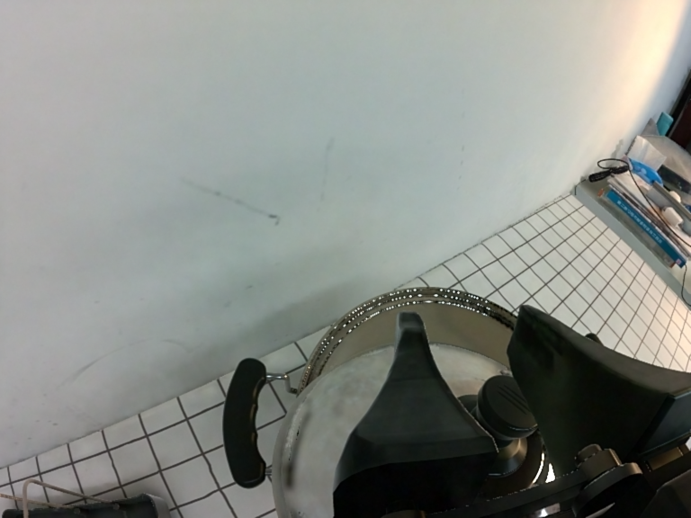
Could you estimate how far the blue book at [629, 209] is from the camera? Tell me briefly.
Answer:
Roughly 637 mm from the viewpoint.
Has the magazine at [629, 187] got more than 280 mm of space between it and the camera?
Answer:
yes
How much distance lies between the magazine at [629, 187] and pixel [121, 400], point to point? Tell me briefly.
Answer:
~1036 mm
Please report the distance between the lens and the black bundled cable at [614, 171]. Tell me briefly.
Answer:
About 685 mm.
At what distance from the camera does pixel [231, 254] appear? Tell me briefly.
Answer:
239 mm or so.
Which is more close to camera, pixel [651, 18] or pixel [181, 95]? Answer in a sentence.
Answer:
Pixel [181, 95] is in front.
